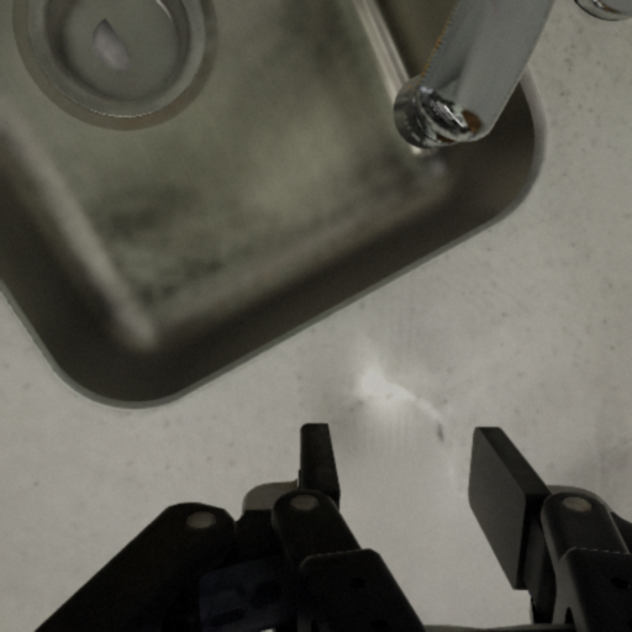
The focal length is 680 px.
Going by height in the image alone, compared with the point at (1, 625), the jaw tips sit higher.
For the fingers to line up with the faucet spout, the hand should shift 1.6cm right.
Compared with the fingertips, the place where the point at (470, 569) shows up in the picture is lower.
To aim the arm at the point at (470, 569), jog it 7.4cm right and 15.4cm down.
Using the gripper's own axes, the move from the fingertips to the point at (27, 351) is 14.5cm left, 1.4cm down and 14.3cm forward.
